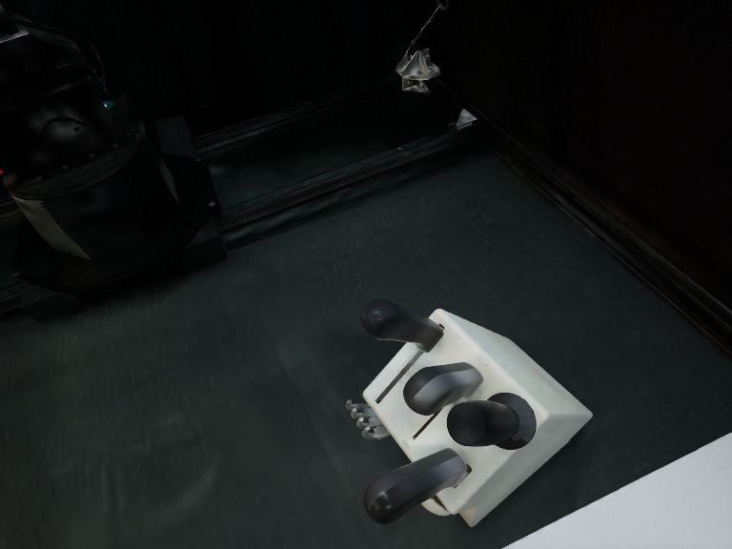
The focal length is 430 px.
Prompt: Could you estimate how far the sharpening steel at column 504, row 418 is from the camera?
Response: 15.6 centimetres

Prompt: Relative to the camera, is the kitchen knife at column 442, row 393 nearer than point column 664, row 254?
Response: Yes

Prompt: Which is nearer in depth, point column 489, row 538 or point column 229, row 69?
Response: Point column 489, row 538

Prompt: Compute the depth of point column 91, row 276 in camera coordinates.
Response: 39.7 centimetres

